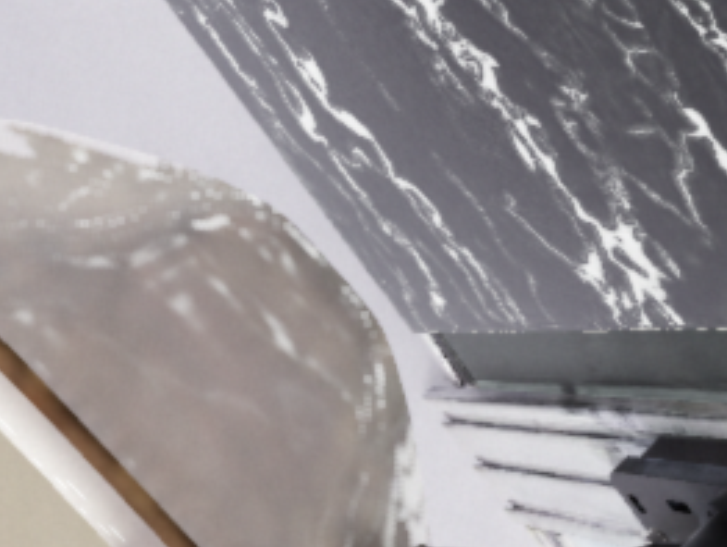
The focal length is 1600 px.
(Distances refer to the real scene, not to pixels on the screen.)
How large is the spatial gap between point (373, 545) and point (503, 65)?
453 mm

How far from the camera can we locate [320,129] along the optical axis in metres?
0.725

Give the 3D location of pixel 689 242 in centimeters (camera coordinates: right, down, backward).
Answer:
(10.9, -1.0, -52.8)

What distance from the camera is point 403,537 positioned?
12.7 cm

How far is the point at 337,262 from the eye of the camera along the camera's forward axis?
2.808 ft

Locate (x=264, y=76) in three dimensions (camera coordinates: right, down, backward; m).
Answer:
(-0.045, -0.090, -0.736)

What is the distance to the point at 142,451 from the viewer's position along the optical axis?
80 mm

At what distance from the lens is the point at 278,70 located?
2.356 feet

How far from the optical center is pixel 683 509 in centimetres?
62.5

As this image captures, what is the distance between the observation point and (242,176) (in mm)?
839

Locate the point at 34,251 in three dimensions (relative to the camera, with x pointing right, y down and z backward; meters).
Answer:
(-0.018, -0.001, -0.090)

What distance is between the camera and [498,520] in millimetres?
885

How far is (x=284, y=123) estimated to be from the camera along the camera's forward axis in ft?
2.484

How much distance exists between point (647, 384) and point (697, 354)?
57 mm
